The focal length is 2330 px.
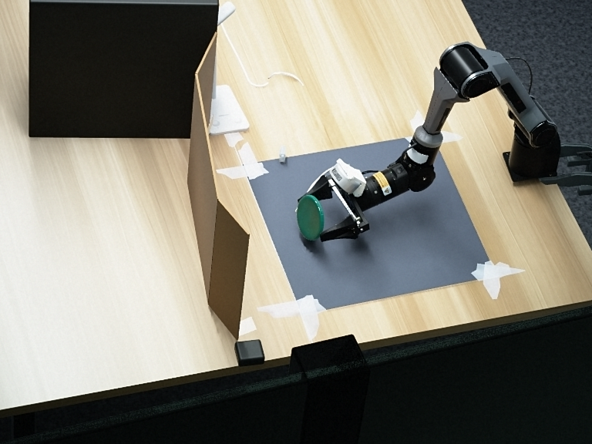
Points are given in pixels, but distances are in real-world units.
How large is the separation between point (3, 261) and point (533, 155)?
1068 mm

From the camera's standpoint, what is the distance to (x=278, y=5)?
498.8 centimetres

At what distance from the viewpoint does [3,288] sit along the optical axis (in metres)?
4.39

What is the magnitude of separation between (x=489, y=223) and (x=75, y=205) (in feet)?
2.67

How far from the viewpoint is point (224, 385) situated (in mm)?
5197

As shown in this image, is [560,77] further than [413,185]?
Yes

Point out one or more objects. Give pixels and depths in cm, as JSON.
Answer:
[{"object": "green round disc", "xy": [310, 206], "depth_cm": 448.6}, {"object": "power brick", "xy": [256, 354], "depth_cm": 431.2}]

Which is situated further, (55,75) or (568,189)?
(568,189)

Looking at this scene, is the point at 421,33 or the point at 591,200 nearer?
the point at 421,33

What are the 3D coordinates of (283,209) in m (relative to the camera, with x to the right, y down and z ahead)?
(-0.025, -0.025, 4.591)

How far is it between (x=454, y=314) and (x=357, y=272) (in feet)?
0.68

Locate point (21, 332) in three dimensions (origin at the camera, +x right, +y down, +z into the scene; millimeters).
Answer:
(-510, 205, 4327)

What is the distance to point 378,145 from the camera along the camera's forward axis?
15.525ft

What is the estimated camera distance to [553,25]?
6090 millimetres

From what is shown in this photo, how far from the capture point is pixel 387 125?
187.94 inches

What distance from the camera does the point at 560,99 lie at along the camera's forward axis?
19.376 ft

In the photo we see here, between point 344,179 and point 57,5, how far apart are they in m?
0.63

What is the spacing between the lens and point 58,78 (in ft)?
14.90
